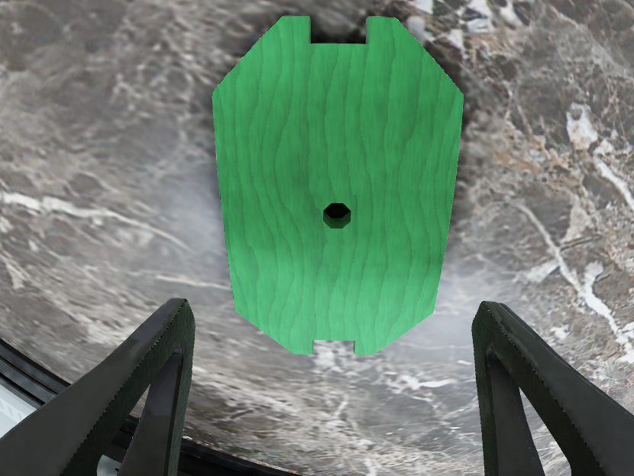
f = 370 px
Pixel (220,395) or the board at (271,132): which one is nearer the camera? Answer: the board at (271,132)
Which would the camera see as farther away: pixel (34,300) or pixel (24,106)? Answer: pixel (34,300)
How far is pixel (317,256) from me, looking through this camera? Answer: about 11.4 centimetres
Let me check the distance from the board at (271,132) to pixel (220,395). Answer: about 12.8 centimetres
which one is more distant pixel (299,456) or pixel (557,150) Answer: pixel (299,456)
camera to pixel (317,399) distance pls Answer: about 15.9 centimetres
